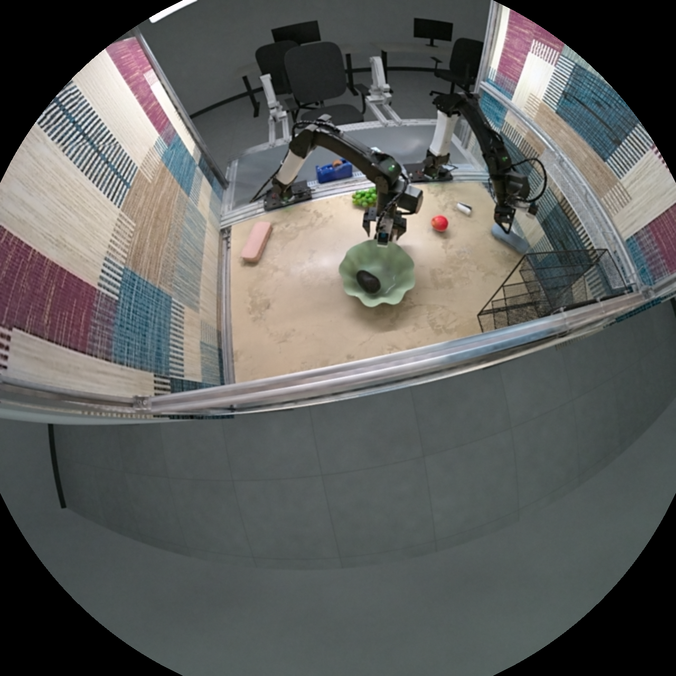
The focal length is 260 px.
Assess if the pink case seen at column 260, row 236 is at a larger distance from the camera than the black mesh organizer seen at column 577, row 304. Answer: Yes
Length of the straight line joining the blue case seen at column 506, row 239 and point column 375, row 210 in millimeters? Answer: Approximately 504 mm
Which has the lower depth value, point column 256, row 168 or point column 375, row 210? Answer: Point column 375, row 210
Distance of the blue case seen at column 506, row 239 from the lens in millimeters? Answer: Approximately 748 mm
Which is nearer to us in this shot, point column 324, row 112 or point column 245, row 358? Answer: Point column 245, row 358
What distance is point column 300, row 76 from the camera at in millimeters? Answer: Approximately 1252 mm
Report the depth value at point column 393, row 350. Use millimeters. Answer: Approximately 728 mm
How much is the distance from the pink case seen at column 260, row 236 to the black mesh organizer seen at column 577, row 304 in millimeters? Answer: Approximately 956 mm
